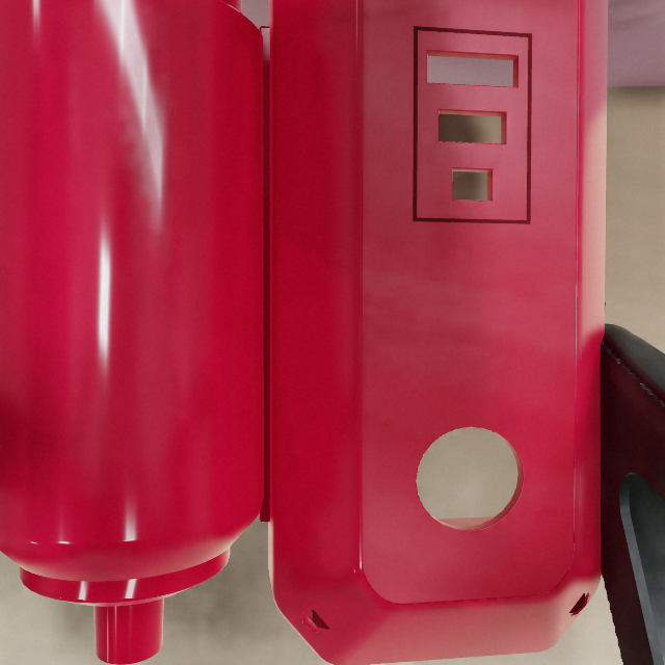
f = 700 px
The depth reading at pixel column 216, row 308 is 7.5 cm.
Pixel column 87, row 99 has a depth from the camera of 6.8 cm.
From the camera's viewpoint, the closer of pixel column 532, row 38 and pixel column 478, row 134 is pixel column 532, row 38.
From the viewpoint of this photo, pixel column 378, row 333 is 7.2 cm away.
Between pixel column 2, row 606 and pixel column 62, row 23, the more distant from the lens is pixel column 2, row 606.
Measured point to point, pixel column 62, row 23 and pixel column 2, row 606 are 14.9 cm apart.
